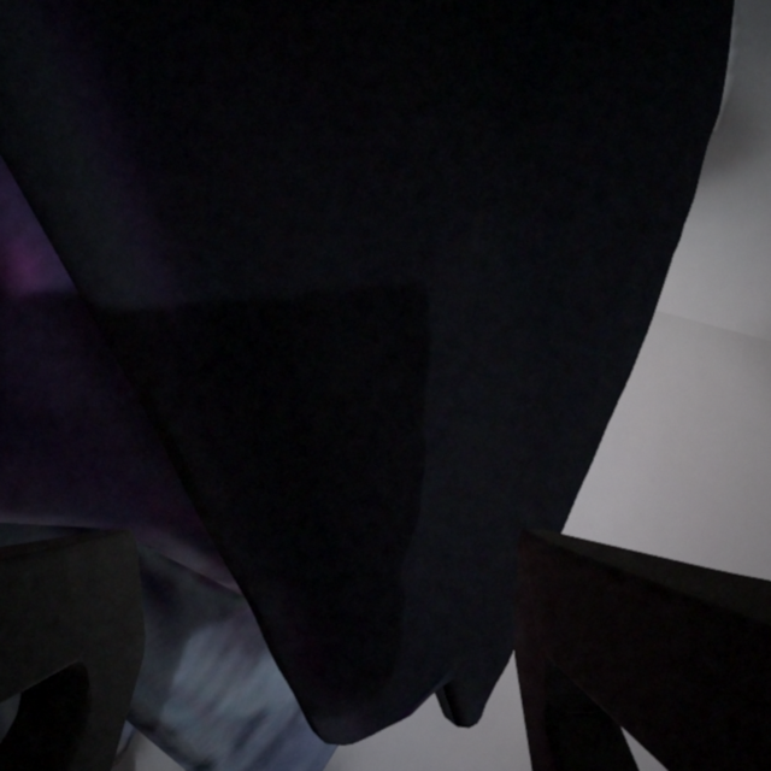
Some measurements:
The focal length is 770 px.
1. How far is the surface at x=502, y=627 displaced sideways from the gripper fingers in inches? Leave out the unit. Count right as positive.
1.2
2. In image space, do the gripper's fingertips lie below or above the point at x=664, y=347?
Below
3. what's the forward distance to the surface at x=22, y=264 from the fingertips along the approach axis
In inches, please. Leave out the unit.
0.4
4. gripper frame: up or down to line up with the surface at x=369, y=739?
down
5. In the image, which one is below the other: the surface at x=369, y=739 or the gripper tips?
The surface at x=369, y=739
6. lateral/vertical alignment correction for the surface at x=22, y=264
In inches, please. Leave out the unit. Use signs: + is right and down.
(-1.3, -1.3)
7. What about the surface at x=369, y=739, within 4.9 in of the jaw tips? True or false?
False
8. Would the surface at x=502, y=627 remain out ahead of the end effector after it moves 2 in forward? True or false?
True
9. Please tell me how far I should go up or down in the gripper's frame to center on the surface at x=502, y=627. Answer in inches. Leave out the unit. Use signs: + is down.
2.1
